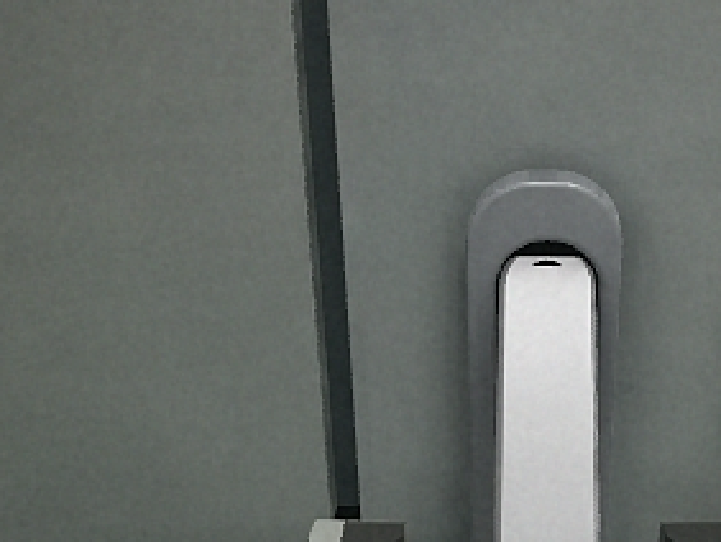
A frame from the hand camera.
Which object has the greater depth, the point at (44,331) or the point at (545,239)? the point at (44,331)
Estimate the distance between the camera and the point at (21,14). 0.202 meters
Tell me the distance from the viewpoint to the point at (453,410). 0.222 meters
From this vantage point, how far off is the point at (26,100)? 0.208 meters
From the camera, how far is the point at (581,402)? 0.187 meters
